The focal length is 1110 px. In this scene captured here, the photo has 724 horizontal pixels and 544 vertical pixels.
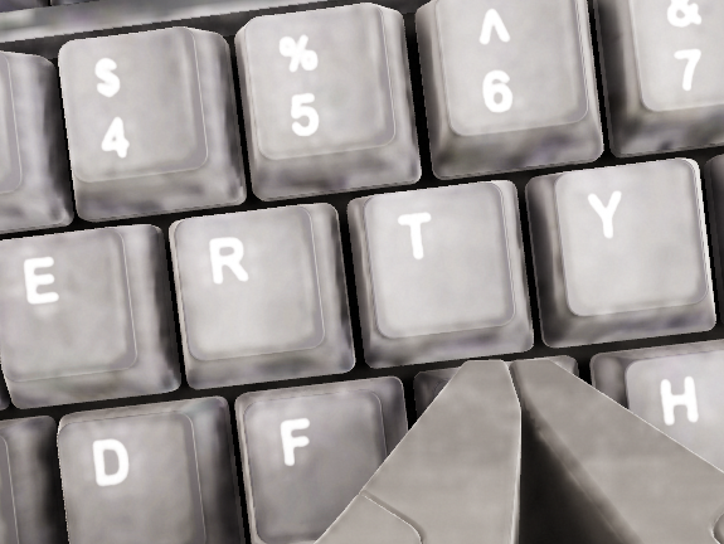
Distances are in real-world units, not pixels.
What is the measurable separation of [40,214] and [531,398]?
5.6cm

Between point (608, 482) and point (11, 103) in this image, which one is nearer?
point (608, 482)

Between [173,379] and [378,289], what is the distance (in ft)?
0.08

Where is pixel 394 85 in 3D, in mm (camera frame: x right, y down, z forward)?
(3, -19, 111)

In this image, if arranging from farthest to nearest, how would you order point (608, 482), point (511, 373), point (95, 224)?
point (95, 224) → point (511, 373) → point (608, 482)

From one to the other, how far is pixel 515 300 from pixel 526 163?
0.01 m

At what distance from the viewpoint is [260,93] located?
0.11m

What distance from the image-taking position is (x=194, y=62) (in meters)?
0.11

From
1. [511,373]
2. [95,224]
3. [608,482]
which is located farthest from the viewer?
[95,224]

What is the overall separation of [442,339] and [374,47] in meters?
0.03

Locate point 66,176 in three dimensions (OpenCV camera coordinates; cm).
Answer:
(-3.2, -1.0, 12.0)

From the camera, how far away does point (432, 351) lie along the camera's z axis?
115mm

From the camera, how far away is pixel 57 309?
4.45 inches

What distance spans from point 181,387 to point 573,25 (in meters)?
0.06

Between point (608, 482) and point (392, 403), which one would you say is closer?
point (608, 482)

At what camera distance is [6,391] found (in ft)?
0.40

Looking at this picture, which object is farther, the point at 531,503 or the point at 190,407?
the point at 190,407

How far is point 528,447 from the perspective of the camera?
0.09 m

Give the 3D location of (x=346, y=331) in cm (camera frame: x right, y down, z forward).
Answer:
(-0.2, 0.6, 11.6)

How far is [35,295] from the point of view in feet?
0.37

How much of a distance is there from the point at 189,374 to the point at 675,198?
0.172 feet

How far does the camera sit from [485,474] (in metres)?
0.08

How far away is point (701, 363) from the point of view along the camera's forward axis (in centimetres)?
10.9
